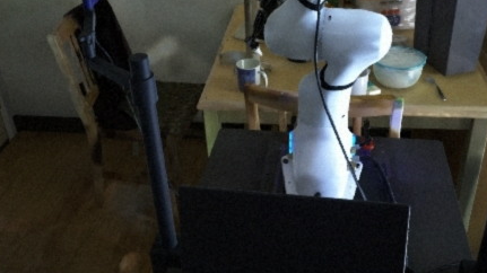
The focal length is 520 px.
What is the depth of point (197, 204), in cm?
78.3
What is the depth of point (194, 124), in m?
2.821
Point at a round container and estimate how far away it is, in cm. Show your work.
Location: (383, 78)
Endpoints: (375, 75), (419, 77)
Apparent size = √((419 - 375)² + (77 - 75)²) = 44 px
Actual size ≈ 12.9 cm
Depth = focal length × actual size / apparent size = 520 × 12.9 / 44 = 152.5 cm
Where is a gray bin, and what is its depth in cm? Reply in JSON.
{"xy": [459, 21], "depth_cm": 156.6}
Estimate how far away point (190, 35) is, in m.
2.555
